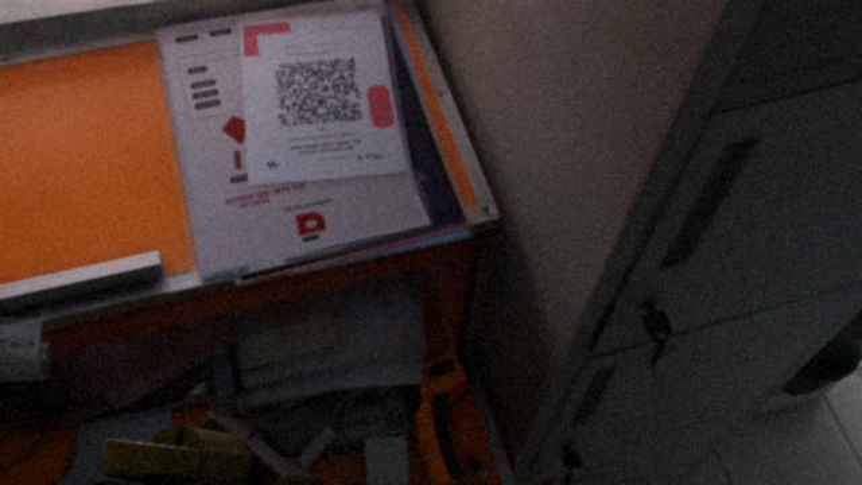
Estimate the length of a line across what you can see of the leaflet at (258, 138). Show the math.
Real size: about 22.2 cm
Endpoints: (176, 154), (405, 112)
Size in the image = sqrt((405 - 176)^2 + (154 - 112)^2) = 233 px
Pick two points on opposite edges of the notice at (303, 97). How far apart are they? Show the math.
Real size: about 14.7 cm
Endpoints: (244, 103), (393, 90)
Size in the image = sqrt((393 - 244)^2 + (103 - 90)^2) = 150 px
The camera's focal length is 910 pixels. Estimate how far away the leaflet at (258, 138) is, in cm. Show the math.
Distance from the camera = focal length * real size / size in the image = 910 * 22.2 / 233 = 86.7 cm
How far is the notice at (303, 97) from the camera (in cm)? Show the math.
Distance from the camera = focal length * real size / size in the image = 910 * 14.7 / 150 = 89.2 cm
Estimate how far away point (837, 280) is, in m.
0.883
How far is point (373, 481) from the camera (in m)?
0.994
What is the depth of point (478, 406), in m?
1.076
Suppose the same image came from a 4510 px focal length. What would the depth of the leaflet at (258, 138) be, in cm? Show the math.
Distance from the camera = focal length * real size / size in the image = 4510 * 22.2 / 233 = 429.7 cm
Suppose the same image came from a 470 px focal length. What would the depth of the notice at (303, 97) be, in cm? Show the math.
Distance from the camera = focal length * real size / size in the image = 470 * 14.7 / 150 = 46.1 cm
